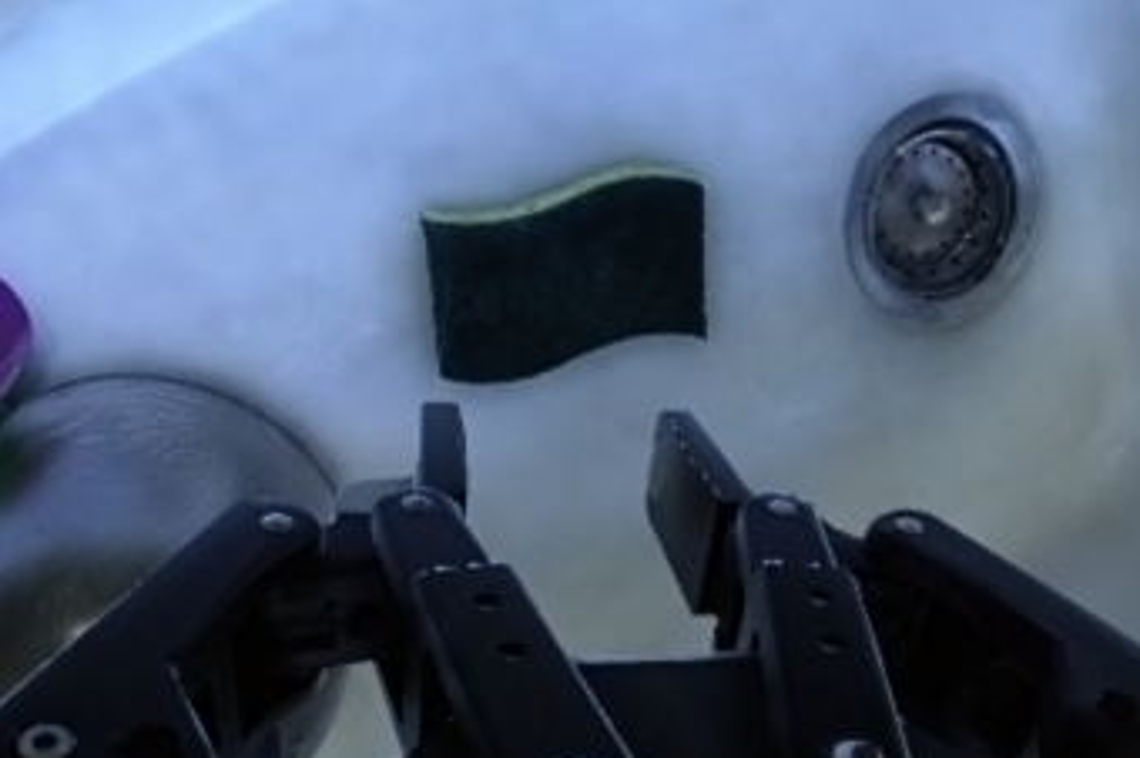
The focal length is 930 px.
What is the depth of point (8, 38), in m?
0.190
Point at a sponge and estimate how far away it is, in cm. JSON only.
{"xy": [504, 306], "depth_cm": 36.9}
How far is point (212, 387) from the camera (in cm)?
38.2
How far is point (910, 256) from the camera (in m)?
0.427
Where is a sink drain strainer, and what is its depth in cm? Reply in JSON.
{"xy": [940, 206], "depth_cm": 40.0}
